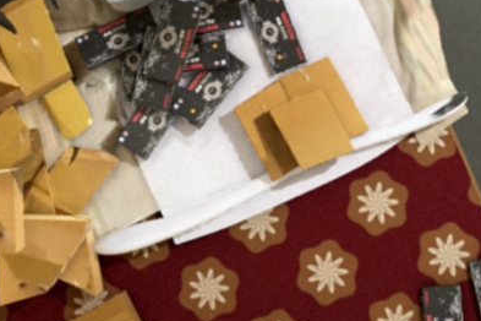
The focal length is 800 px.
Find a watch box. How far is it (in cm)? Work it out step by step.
Location: (198, 94)
Endpoints: (184, 118), (234, 55)
Apparent size = √((234 - 184)² + (118 - 55)²) = 80 px
True size ≈ 18.1 cm
Depth = focal length · true size / apparent size = 800 · 18.1 / 80 = 181.0 cm
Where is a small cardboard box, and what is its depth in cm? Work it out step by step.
Location: (75, 115)
Endpoints: (54, 89), (82, 130)
Apparent size = √((82 - 54)² + (130 - 89)²) = 50 px
True size ≈ 11.4 cm
Depth = focal length · true size / apparent size = 800 · 11.4 / 50 = 182.4 cm
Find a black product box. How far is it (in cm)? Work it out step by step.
Location: (290, 49)
Endpoints: (258, 38), (292, 25)
Apparent size = √((292 - 258)² + (38 - 25)²) = 36 px
True size ≈ 8.3 cm
Depth = focal length · true size / apparent size = 800 · 8.3 / 36 = 184.4 cm
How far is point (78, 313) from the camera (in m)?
1.818
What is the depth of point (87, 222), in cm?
171.4
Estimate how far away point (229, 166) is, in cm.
180.5
